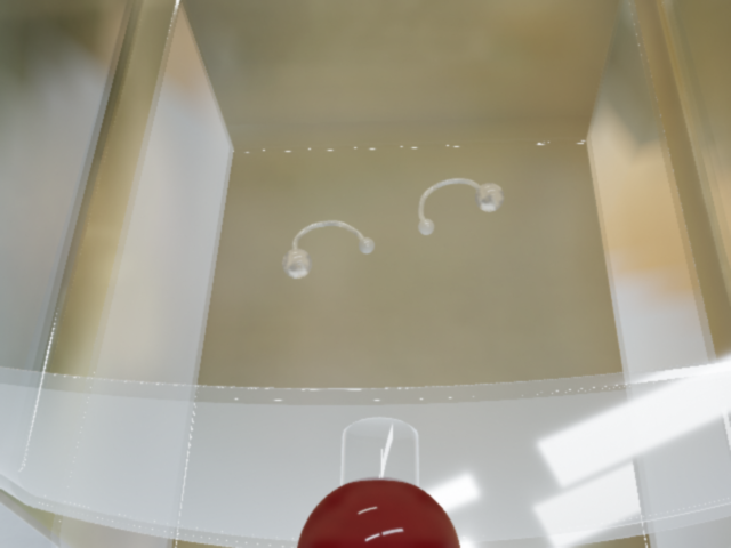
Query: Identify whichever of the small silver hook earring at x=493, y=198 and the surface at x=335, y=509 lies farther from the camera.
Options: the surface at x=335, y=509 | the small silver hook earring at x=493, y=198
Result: the small silver hook earring at x=493, y=198
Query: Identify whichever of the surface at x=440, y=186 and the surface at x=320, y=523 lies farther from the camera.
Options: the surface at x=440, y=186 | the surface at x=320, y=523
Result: the surface at x=440, y=186
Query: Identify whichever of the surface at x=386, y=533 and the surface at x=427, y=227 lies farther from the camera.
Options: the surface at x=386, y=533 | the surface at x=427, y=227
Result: the surface at x=427, y=227
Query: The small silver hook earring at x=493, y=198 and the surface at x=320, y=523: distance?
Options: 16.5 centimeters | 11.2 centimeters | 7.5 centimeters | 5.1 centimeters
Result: 7.5 centimeters
